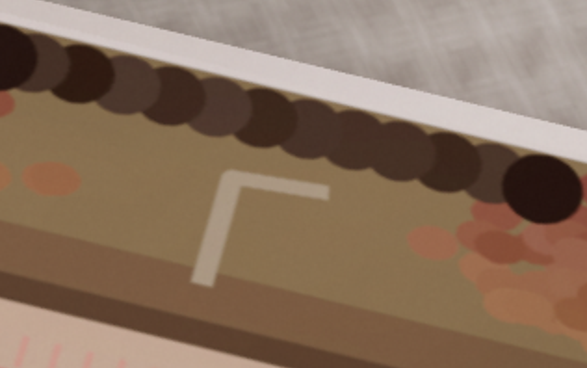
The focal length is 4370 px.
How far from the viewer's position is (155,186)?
18.71 inches

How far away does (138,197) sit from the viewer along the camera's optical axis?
18.66 inches

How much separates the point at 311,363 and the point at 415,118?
0.122ft

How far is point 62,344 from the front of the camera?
0.460m

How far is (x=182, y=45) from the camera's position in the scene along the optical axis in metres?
0.489

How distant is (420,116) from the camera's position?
48.7cm

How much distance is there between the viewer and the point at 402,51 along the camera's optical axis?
1.637 ft

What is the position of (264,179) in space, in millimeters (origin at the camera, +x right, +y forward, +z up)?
(-3, 478, 1)

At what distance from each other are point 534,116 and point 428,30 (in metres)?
0.017

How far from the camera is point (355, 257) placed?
473 millimetres

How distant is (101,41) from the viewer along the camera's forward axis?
0.488 metres

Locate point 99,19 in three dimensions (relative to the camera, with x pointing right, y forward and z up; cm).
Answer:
(-2.2, 49.0, 1.8)

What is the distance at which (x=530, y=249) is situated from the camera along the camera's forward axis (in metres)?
0.477

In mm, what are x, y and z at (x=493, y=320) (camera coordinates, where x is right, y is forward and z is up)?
(21, 470, -15)
